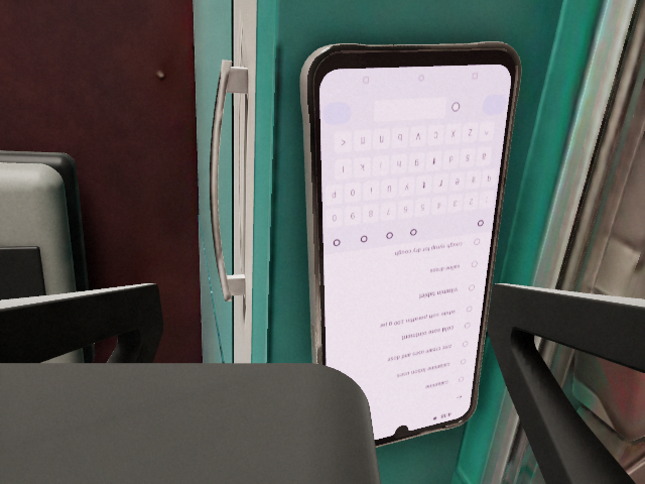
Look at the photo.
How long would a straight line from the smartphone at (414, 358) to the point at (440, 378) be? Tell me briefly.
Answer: About 19 millimeters apart.
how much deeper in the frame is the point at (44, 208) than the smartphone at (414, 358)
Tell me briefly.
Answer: Roughly 596 millimeters farther from the camera.
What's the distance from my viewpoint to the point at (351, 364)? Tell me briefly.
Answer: The point at (351, 364) sits about 178 millimeters away.
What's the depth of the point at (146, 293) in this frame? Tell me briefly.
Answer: Roughly 111 millimeters from the viewpoint.
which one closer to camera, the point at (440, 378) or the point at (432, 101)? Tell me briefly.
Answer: The point at (432, 101).
